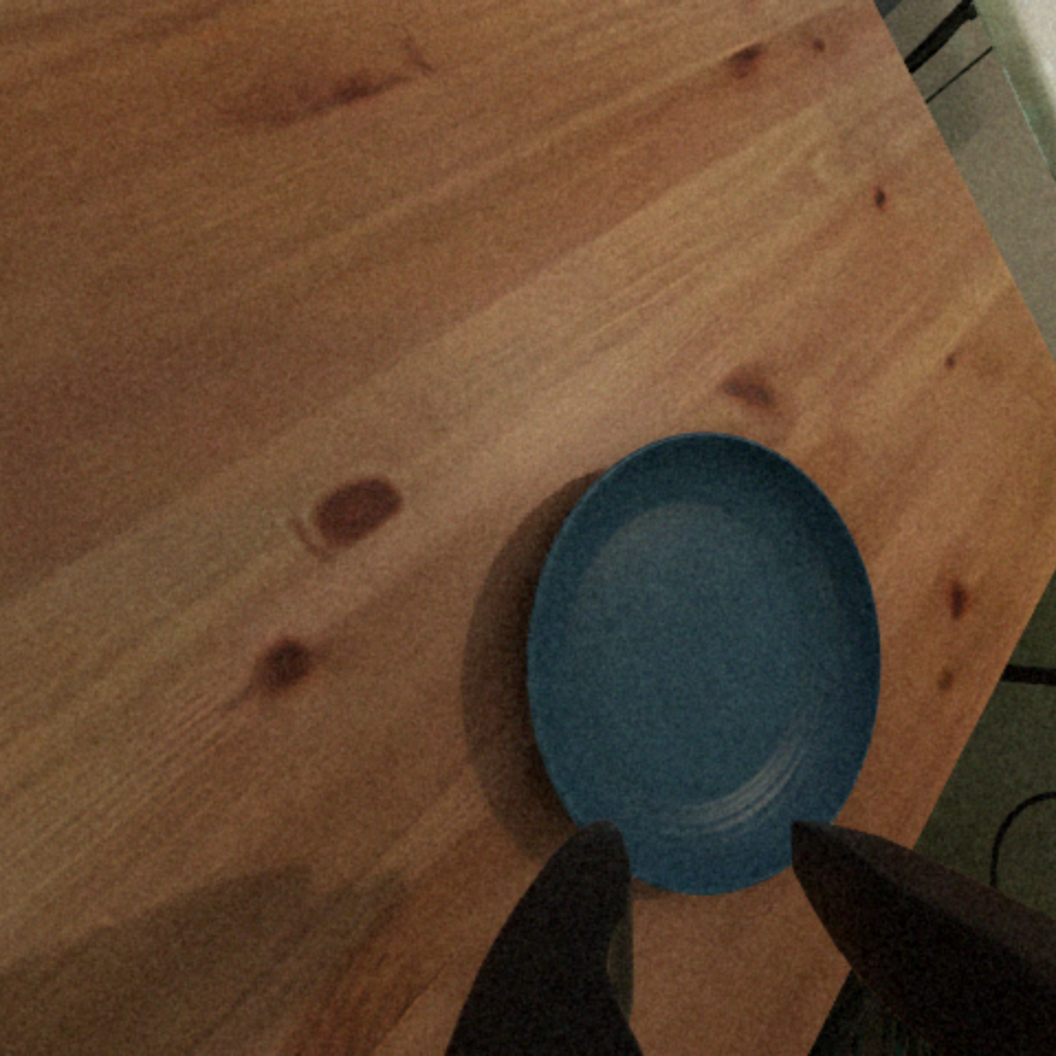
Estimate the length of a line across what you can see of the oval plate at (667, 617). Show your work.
Real size ~ 19.7 cm
Opposite edges: (704, 431), (704, 895)
Apparent size = 895 - 431 = 464 px
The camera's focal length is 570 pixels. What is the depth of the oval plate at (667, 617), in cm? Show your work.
Distance = focal length * real size / apparent size = 570 * 19.7 / 464 = 24.2 cm
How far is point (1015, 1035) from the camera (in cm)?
7.4
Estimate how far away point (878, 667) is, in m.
0.285
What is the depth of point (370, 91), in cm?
23.2
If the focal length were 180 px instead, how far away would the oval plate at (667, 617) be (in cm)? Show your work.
Distance = focal length * real size / apparent size = 180 * 19.7 / 464 = 7.6 cm
